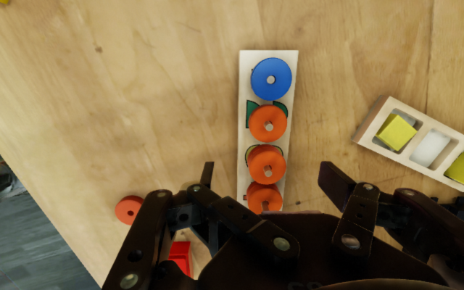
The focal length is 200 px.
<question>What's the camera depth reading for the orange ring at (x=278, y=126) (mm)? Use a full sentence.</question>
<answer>The range from the camera to the orange ring at (x=278, y=126) is 190 mm.</answer>
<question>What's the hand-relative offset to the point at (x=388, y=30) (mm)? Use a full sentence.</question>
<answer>For the jaws to reach the point at (x=388, y=30), they need to travel 121 mm right, 112 mm up and 53 mm forward.</answer>
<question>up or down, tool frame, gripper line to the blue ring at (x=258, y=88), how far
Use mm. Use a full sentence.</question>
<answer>Looking through the wrist camera, the vertical separation between the gripper's forward line and the blue ring at (x=258, y=88) is 62 mm up.</answer>
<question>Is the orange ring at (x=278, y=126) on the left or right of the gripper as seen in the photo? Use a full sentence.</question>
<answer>Relative to my fingers, the orange ring at (x=278, y=126) is on my right.</answer>
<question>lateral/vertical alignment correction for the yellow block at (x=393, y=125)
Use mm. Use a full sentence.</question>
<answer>Relative to where the gripper currently aims, the yellow block at (x=393, y=125) lies 138 mm right and 24 mm up.</answer>
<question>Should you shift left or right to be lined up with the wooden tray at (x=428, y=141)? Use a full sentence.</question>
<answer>Horizontally, the wooden tray at (x=428, y=141) is offset from the gripper to the right.</answer>
